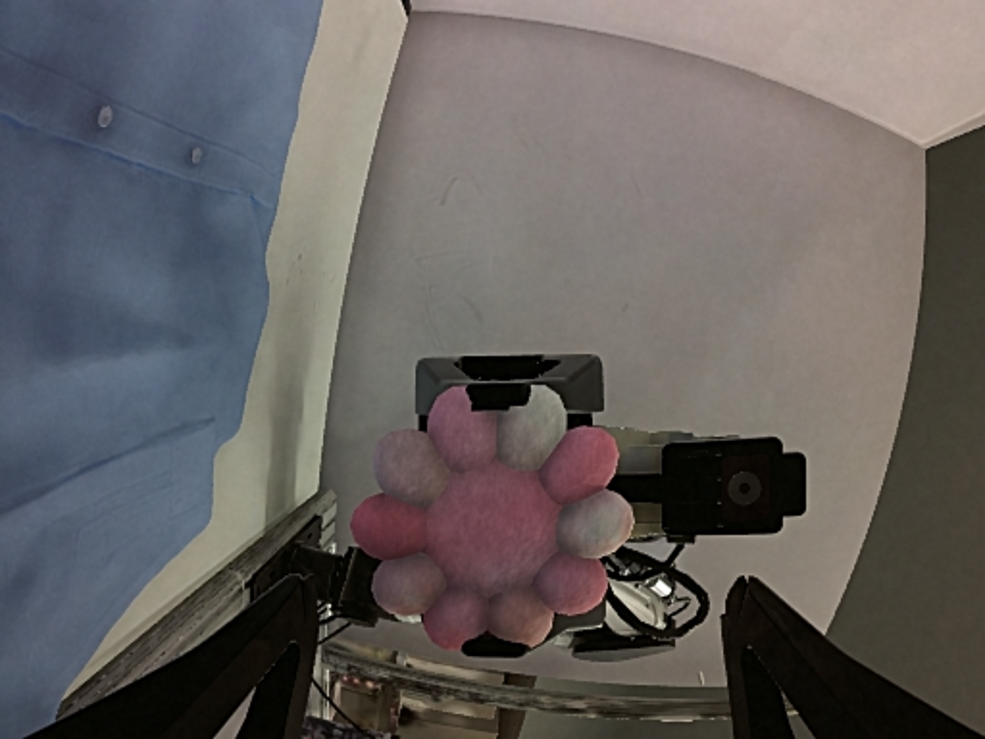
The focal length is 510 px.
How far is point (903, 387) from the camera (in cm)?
66.8
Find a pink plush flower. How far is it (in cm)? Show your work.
Location: (451, 557)
Endpoints: (352, 520), (632, 513)
Size in the image = sqrt((632 - 352)^2 + (520 - 513)^2) = 280 px
Physical size ≈ 6.4 cm
Distance from the camera = focal length * physical size / size in the image = 510 * 6.4 / 280 = 11.7 cm
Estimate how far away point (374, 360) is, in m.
0.71
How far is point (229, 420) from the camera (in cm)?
39.4
